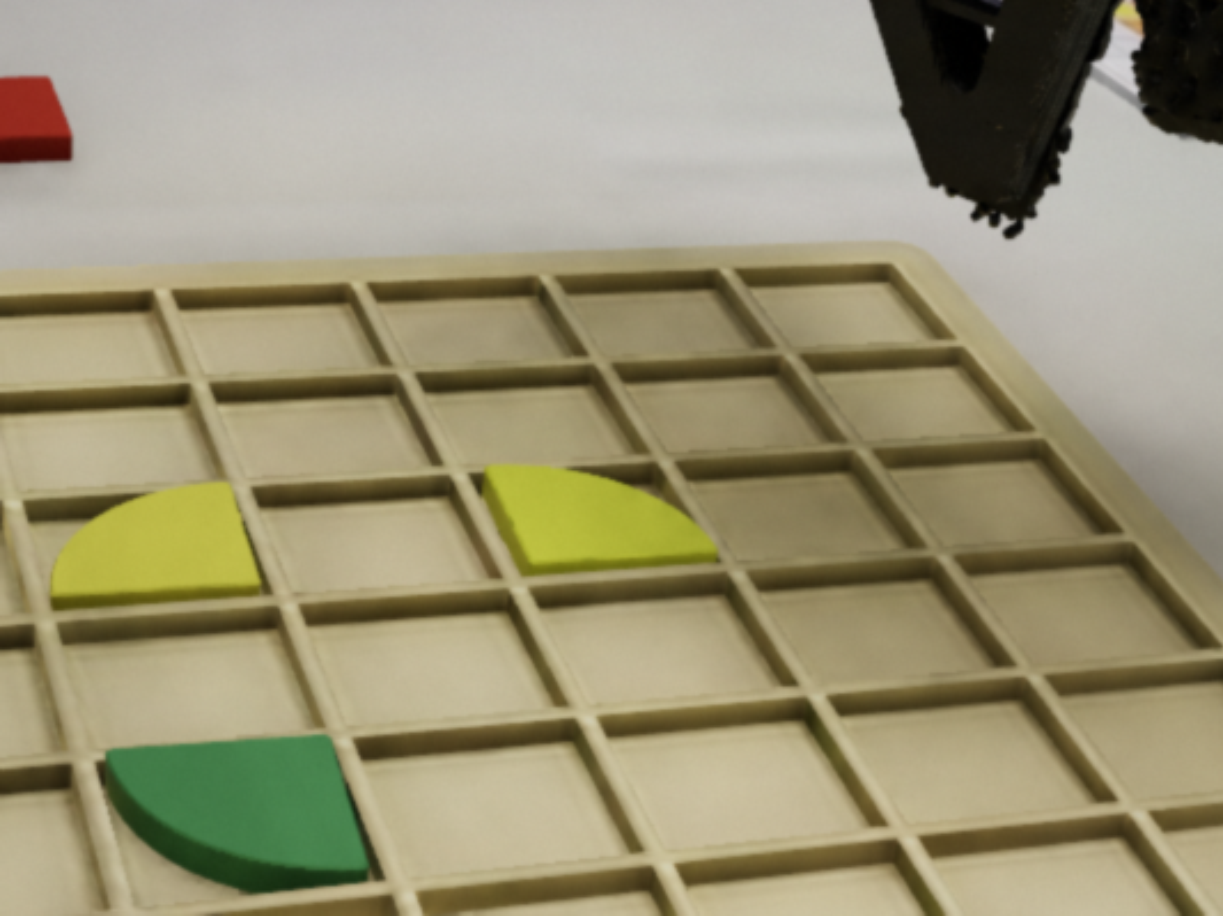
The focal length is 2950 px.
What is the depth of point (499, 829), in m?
0.34
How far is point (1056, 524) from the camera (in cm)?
41.7
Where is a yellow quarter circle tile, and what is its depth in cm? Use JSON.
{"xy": [556, 536], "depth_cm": 38.9}
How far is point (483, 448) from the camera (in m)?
0.42
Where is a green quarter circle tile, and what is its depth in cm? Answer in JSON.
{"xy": [294, 841], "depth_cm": 32.4}
